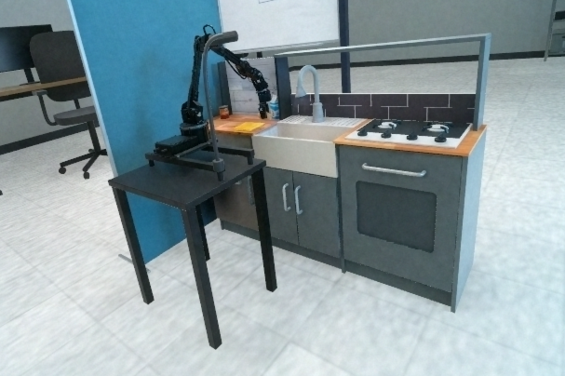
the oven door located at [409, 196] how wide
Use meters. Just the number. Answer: 0.35
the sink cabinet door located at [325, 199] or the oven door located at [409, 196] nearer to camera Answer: oven door
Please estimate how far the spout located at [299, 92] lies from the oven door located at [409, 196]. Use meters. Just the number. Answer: 0.53
